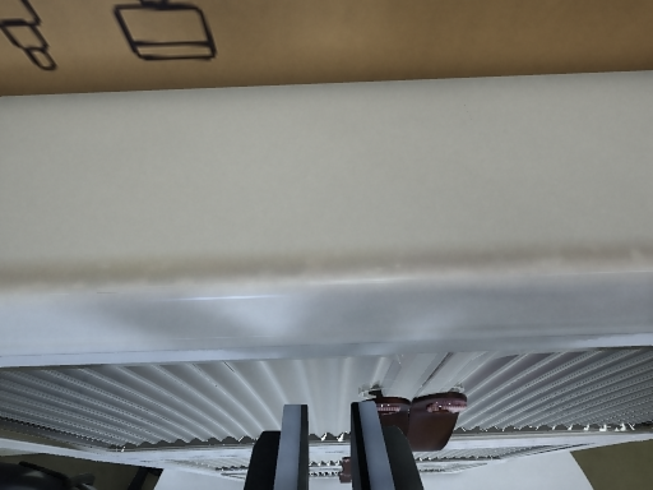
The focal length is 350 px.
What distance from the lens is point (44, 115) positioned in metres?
0.077

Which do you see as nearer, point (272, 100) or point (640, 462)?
point (272, 100)

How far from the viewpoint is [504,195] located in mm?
62

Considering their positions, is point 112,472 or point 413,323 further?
point 112,472

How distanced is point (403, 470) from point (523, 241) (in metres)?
0.056

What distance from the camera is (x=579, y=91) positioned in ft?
0.261

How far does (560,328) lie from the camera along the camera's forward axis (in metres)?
0.065

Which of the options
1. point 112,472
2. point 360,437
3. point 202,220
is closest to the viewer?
point 202,220

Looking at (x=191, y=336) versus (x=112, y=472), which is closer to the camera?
(x=191, y=336)

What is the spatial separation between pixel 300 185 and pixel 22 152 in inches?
2.22

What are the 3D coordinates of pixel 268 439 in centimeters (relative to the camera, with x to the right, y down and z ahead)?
(-1.4, 4.8, 8.7)

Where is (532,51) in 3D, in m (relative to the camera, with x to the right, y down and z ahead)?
(0.046, -0.043, 0.079)

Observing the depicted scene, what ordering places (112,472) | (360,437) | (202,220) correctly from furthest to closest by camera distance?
(112,472) → (360,437) → (202,220)

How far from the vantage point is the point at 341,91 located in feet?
0.265

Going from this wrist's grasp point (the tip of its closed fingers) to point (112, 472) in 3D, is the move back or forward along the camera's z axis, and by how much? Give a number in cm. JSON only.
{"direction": "forward", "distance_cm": 124.7}

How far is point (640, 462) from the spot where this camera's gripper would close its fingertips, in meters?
1.898

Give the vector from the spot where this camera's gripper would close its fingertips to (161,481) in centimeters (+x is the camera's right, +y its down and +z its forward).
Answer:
(-34.1, 43.5, 62.6)

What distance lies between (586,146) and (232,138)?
0.229 feet

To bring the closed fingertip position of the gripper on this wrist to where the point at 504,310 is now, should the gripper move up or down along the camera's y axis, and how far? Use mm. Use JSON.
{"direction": "up", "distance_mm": 40}

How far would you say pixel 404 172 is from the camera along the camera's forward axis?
0.065m

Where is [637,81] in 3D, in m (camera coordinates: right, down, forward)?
(0.072, -0.038, 0.081)

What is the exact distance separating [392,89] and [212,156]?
0.142ft

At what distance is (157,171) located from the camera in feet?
0.217

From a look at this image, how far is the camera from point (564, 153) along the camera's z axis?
0.068 meters

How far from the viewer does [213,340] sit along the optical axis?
6.4 cm

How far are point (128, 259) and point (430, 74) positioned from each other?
0.244 feet

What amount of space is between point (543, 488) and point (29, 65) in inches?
37.99
